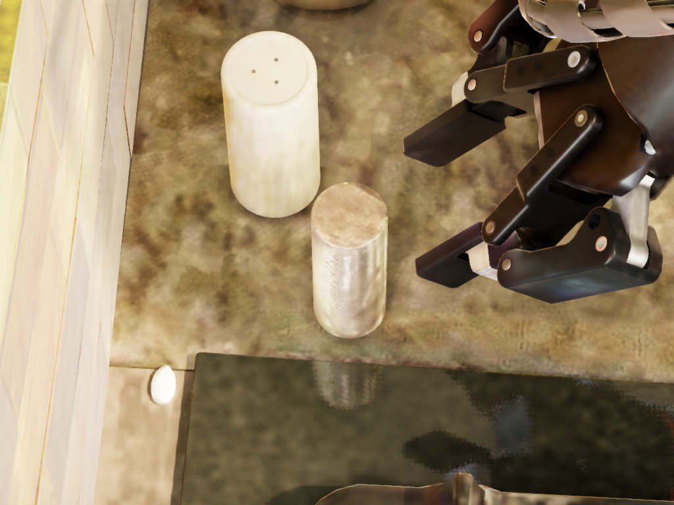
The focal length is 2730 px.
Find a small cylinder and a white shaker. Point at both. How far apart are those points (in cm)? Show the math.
Small cylinder: at (362, 285), depth ≈ 107.9 cm
White shaker: at (261, 111), depth ≈ 106.9 cm
Gap in the image plane ≈ 7.9 cm
Depth gap = 107.9 - 106.9 = 1.0 cm
Total distance = √(gap in the image plane² + depth gap²) = √(7.9² + 1.0²) = 8.0 cm
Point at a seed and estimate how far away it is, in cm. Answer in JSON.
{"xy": [160, 396], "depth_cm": 110.5}
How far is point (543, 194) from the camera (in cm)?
98.7
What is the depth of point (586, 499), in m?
1.051
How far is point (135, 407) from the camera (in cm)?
110.6
